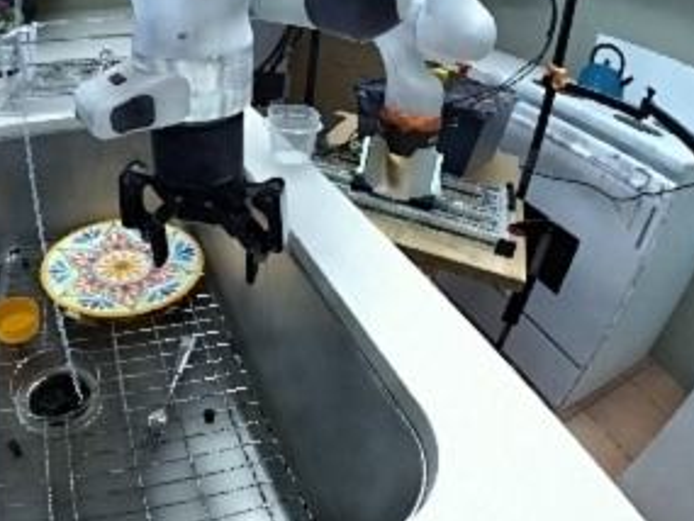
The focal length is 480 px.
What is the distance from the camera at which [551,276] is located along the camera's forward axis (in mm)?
1404

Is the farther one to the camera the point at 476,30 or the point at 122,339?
the point at 476,30

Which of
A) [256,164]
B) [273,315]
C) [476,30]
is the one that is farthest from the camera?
[476,30]

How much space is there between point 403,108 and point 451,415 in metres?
0.654

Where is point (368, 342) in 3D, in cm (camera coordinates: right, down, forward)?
(1.7, 6.1, 35.4)

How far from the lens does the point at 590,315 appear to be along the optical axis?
1.286 metres

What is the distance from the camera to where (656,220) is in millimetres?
1054

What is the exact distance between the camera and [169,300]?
63.2 centimetres

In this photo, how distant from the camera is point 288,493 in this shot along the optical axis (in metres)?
0.462

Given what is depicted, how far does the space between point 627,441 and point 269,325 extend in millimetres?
1502

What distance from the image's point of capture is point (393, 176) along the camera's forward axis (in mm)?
900

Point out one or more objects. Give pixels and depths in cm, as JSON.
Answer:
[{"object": "clear plastic container", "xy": [286, 130], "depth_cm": 54.9}, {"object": "steel fork", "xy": [181, 361], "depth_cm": 56.5}]

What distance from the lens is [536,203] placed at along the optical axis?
141.4cm

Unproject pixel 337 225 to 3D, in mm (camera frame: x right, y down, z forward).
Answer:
(-10, -36, 482)

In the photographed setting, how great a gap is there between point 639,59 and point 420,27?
4.413 feet

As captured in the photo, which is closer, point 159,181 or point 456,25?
point 159,181

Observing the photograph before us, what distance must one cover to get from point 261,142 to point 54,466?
0.501 metres

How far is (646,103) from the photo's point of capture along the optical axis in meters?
0.799
